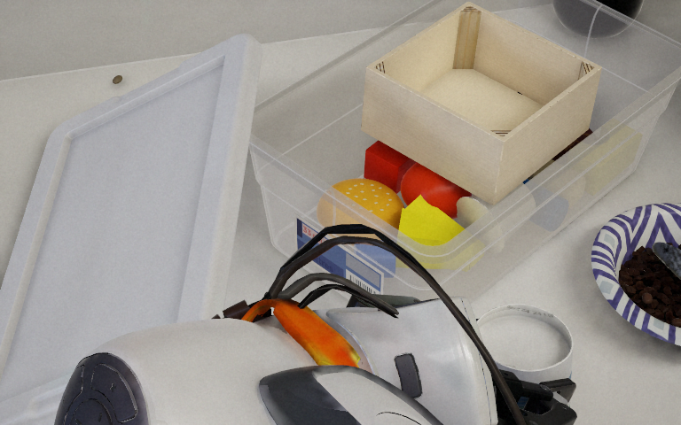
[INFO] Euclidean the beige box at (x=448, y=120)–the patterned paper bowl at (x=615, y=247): 15.7 cm.
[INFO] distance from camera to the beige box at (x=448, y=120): 103.8 cm.
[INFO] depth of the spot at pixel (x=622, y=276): 104.9 cm.
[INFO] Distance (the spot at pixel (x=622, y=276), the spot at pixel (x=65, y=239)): 41.3 cm.
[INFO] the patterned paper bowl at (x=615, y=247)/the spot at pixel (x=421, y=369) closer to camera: The spot at pixel (x=421, y=369).
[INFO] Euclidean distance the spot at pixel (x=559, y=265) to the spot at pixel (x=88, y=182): 36.6 cm.
